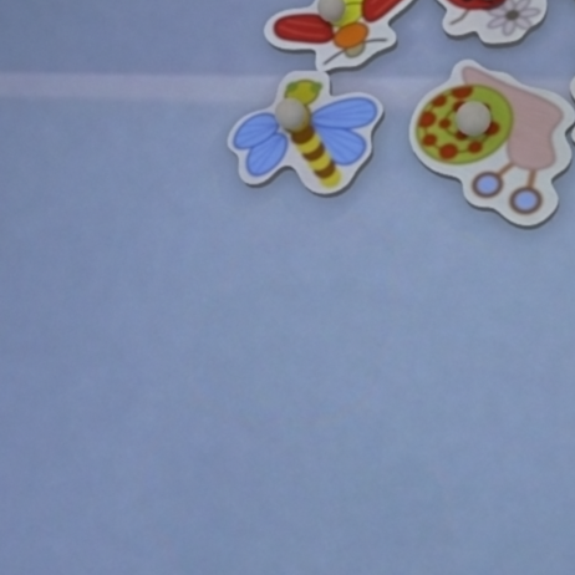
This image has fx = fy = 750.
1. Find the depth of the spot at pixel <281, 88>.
It's 31 centimeters away.
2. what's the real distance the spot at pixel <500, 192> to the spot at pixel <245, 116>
I get 11 centimeters.
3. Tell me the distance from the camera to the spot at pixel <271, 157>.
29 centimeters from the camera.
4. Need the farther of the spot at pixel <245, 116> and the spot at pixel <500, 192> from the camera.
The spot at pixel <245, 116> is the farther one.
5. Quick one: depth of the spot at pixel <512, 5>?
It's 28 centimeters away.
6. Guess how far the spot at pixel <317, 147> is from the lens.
Somewhere near 29 centimeters.
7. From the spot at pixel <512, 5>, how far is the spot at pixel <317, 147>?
Just about 10 centimeters.
